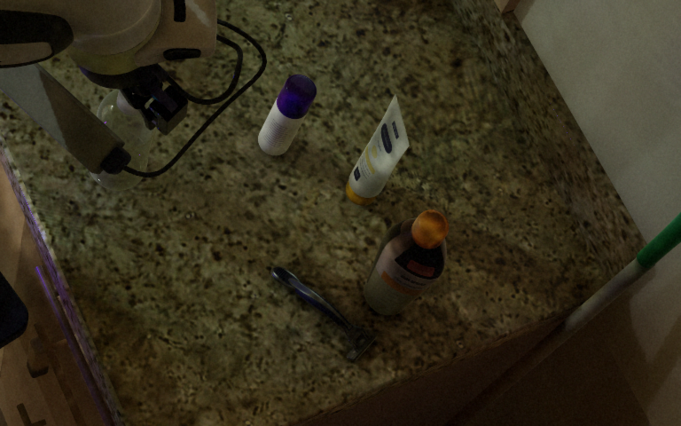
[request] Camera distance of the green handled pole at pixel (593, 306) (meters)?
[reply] 1.58 m
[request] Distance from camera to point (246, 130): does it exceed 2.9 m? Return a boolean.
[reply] false
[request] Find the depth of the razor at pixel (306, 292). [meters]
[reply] 1.54 m
